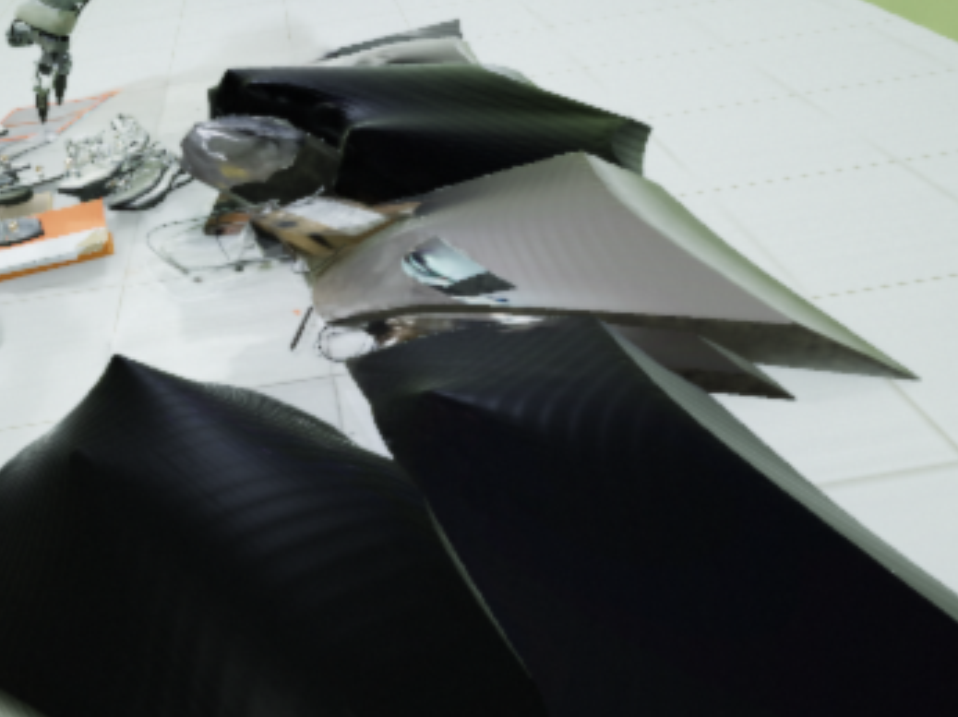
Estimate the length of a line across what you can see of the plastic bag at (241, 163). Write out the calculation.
True size ≈ 33.9 cm
Edges: (177, 163), (339, 163)
Size in pixels = 339 - 177 = 162 px
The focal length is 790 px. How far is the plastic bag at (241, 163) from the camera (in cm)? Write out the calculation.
Distance from the camera = focal length × true size / size in pixels = 790 × 33.9 / 162 = 165.3 cm
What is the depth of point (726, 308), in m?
1.16
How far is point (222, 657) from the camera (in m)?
0.81
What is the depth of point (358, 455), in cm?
105.2
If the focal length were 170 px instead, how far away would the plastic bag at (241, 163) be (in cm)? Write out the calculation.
Distance from the camera = focal length × true size / size in pixels = 170 × 33.9 / 162 = 35.6 cm
